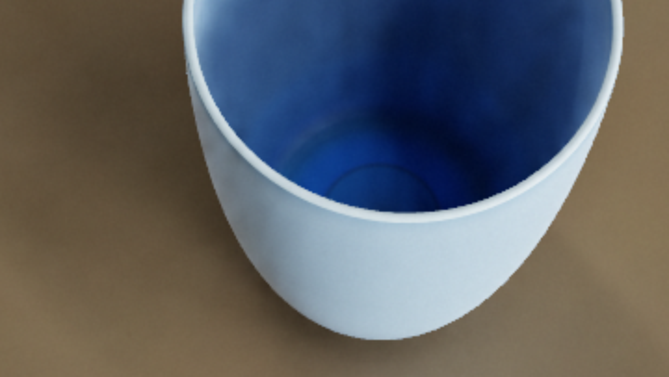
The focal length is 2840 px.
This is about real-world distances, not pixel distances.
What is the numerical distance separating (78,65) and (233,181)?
4.37 inches

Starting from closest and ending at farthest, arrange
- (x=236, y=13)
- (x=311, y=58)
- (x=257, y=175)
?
(x=257, y=175), (x=236, y=13), (x=311, y=58)

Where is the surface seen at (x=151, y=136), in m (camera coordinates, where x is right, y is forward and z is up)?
(-0.039, 0.605, 0.011)

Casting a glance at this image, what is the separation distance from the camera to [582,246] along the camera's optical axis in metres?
0.599

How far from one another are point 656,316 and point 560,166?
4.29 inches

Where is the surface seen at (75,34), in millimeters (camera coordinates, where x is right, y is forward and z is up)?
(-56, 614, 33)

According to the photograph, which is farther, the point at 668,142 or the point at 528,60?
the point at 668,142

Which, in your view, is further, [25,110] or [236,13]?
[25,110]

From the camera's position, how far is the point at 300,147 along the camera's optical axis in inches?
23.68

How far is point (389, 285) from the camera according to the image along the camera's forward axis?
0.522 meters

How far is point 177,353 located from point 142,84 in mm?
61

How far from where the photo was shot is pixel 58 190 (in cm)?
60.0

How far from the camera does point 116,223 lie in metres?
0.598

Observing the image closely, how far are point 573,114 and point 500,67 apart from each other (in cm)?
3.5

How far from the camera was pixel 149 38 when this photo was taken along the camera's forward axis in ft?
2.013

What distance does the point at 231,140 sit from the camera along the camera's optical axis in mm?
492

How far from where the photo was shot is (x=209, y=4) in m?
0.524
